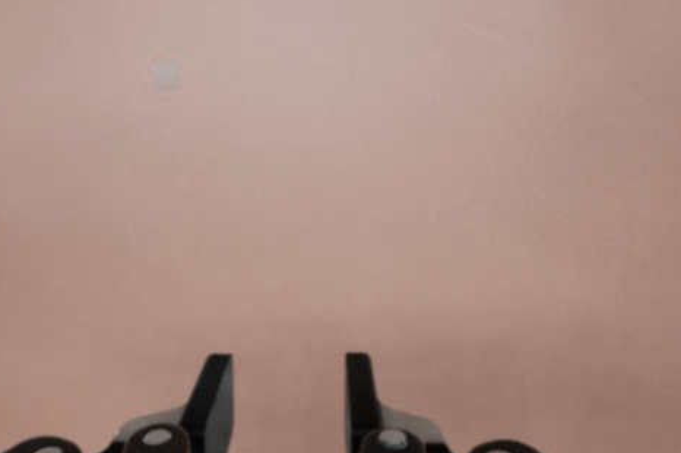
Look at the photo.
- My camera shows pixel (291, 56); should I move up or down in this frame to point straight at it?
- Up
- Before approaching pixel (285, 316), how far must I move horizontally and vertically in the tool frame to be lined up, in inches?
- Left by 1.0 inches, then down by 4.5 inches
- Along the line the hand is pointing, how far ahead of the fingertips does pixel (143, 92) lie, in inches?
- 14.5 inches
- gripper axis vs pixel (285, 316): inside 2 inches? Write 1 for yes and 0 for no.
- 0
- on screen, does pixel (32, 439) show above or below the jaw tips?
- Below
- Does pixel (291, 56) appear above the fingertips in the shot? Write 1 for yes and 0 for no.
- 1
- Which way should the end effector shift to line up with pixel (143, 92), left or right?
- Left
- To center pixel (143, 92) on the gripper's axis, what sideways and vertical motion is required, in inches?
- Left by 5.6 inches, then up by 2.8 inches
